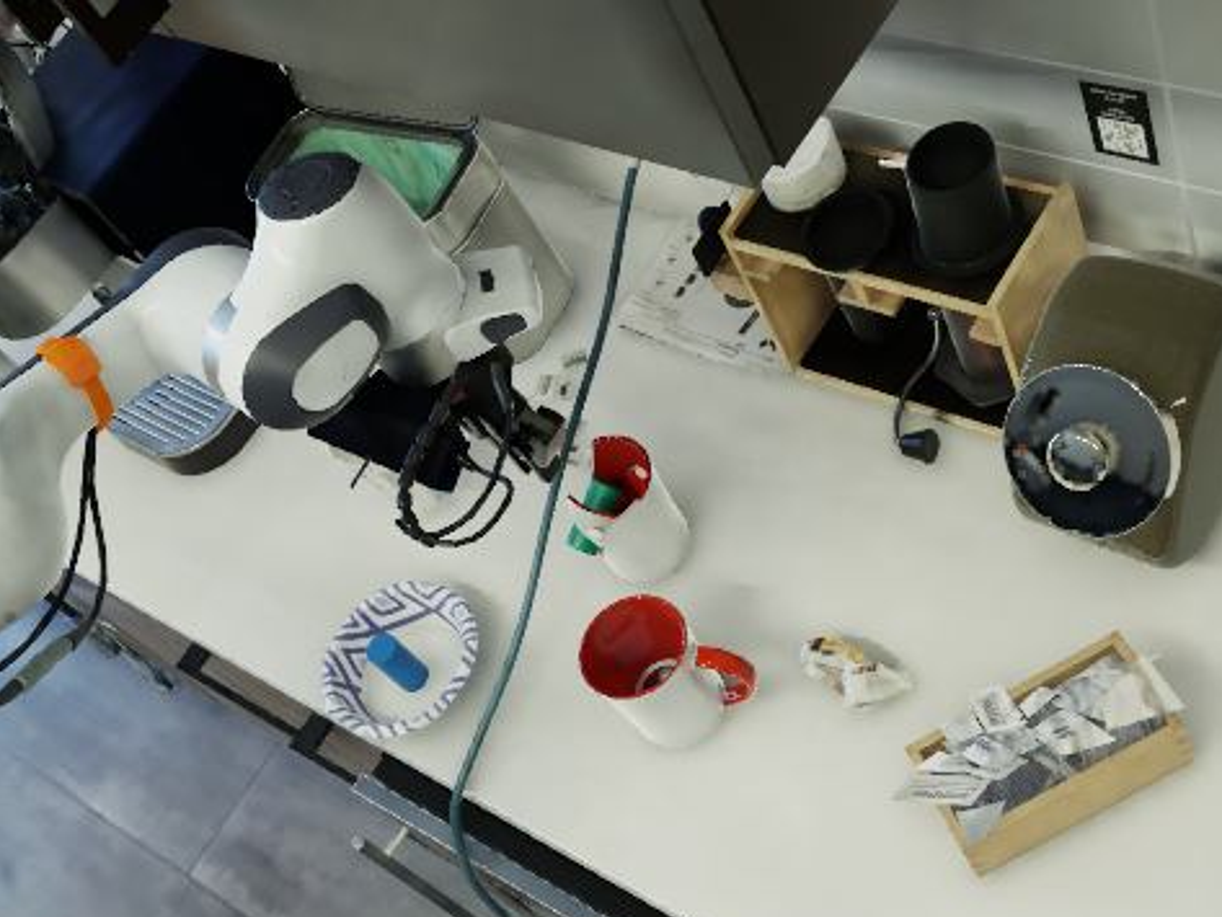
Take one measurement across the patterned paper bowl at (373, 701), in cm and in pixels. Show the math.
Physical span ≈ 15.0 cm
Opposite edges: (351, 730), (447, 586)
Span in the image = √((447 - 351)² + (730 - 586)²) = 173 px
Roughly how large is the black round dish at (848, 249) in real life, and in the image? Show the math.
Physical span ≈ 7.4 cm
Opposite edges: (800, 229), (891, 229)
Span in the image = 891 - 800 = 91 px
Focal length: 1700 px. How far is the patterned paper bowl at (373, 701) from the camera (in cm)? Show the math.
Distance = focal length × physical span / span in the image = 1700 × 15.0 / 173 = 147.4 cm
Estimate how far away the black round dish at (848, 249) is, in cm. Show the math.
Distance = focal length × physical span / span in the image = 1700 × 7.4 / 91 = 138.2 cm
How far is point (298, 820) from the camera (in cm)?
255.7
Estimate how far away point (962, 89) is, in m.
1.275
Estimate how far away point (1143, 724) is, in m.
1.185
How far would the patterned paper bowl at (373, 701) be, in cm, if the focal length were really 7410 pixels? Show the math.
Distance = focal length × physical span / span in the image = 7410 × 15.0 / 173 = 642.5 cm
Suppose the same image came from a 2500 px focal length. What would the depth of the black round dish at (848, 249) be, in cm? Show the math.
Distance = focal length × physical span / span in the image = 2500 × 7.4 / 91 = 203.3 cm
